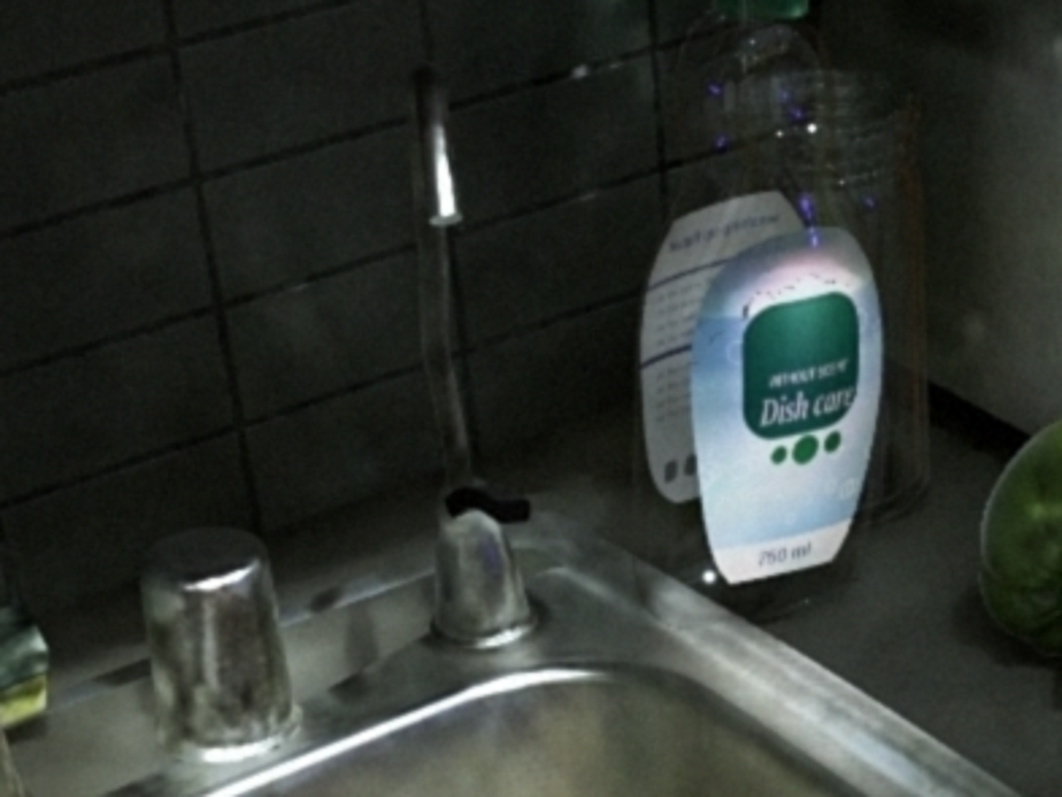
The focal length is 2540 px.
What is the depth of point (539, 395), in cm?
101.9
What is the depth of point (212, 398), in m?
0.937
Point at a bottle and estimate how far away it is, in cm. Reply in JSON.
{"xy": [785, 401], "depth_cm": 83.3}
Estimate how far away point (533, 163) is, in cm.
97.1
